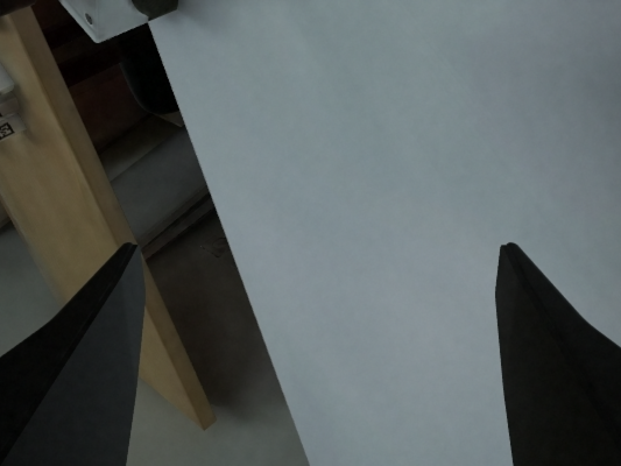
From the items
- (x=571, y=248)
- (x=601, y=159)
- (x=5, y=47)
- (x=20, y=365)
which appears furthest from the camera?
(x=5, y=47)

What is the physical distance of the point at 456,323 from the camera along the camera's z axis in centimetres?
40.0

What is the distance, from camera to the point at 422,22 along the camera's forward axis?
303mm

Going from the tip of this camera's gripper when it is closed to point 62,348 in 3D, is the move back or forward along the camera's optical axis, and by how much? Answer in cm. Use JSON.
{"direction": "back", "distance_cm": 3.4}

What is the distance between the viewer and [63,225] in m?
1.153

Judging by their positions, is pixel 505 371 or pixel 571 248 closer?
pixel 505 371

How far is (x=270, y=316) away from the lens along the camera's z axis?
59.1cm

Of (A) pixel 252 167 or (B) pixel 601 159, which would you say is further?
(A) pixel 252 167

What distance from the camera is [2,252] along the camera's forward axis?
178.1cm

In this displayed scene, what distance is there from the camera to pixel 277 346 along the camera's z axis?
2.015 feet

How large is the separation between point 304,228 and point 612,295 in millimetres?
215

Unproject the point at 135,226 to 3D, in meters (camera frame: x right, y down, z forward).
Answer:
(-0.390, -0.014, 1.645)

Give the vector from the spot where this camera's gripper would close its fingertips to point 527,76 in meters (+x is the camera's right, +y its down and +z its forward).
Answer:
(0.081, -0.067, 0.137)

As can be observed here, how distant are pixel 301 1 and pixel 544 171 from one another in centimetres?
14.5

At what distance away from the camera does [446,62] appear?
0.997 feet

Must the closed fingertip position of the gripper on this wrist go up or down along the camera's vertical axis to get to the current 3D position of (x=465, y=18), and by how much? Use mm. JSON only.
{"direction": "up", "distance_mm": 91}

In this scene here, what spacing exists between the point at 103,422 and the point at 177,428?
1.197 meters

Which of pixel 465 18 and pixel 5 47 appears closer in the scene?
pixel 465 18

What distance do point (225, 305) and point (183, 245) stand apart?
0.830ft

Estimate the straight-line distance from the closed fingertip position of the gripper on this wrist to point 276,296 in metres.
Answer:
0.424

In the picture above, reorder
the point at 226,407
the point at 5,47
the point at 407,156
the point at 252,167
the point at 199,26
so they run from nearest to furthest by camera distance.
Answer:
the point at 407,156 → the point at 199,26 → the point at 252,167 → the point at 5,47 → the point at 226,407

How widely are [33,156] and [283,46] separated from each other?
2.572 ft

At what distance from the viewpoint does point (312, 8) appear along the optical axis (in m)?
0.351

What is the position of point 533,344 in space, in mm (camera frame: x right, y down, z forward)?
(36, 18, 117)

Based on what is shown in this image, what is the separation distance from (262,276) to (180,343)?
0.584 m

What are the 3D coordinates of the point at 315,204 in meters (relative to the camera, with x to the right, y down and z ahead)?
(0.003, -0.017, 0.446)

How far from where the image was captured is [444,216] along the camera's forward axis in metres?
0.358
